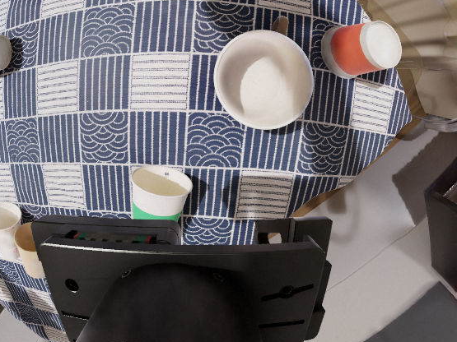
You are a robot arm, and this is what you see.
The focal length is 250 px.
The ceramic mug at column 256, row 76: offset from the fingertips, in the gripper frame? right by 2.9 in, up by 5.6 in and forward by 5.4 in
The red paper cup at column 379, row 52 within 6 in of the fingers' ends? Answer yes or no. no
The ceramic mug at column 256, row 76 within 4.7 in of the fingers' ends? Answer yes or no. no
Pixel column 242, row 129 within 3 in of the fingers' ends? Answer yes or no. no
